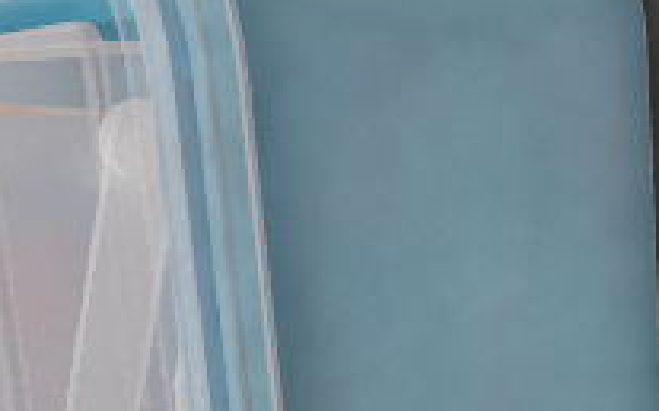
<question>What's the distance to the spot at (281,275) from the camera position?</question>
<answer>About 127mm.</answer>
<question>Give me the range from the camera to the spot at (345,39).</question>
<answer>It's 129mm away.</answer>
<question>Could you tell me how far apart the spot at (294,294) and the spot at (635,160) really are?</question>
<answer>Just about 55mm.</answer>
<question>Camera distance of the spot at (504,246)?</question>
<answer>About 144mm from the camera.</answer>
